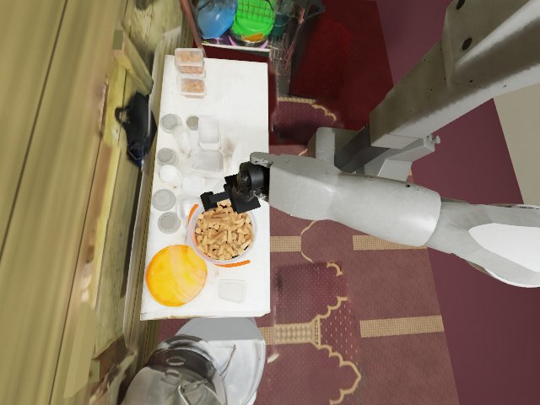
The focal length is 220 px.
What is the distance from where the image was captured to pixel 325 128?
1492 mm

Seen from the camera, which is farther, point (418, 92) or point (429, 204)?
point (418, 92)

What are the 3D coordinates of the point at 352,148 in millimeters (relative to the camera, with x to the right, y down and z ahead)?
(450, -293, 1224)

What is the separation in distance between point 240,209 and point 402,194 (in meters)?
0.354

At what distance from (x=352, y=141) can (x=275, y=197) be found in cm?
96.8

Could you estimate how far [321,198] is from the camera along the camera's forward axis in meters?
0.386

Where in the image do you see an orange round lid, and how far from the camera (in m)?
(174, 270), 0.787 m

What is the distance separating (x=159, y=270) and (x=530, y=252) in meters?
0.892

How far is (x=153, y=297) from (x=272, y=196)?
2.021 ft

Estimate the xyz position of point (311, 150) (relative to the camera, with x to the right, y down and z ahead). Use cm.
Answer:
(28.8, -35.8, 154.3)

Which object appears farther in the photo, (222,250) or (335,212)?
(222,250)

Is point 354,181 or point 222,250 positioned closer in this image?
point 354,181

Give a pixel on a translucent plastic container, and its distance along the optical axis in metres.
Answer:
(197, 187), 0.809 metres

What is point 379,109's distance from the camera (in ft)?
3.174

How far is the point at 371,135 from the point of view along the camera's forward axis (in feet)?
3.321

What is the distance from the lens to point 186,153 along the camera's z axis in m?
0.826

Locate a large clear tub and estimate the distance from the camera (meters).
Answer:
[194,241], 0.681 meters

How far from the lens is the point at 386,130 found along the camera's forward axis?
905 mm

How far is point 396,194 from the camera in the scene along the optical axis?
1.145ft

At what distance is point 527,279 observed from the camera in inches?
11.95
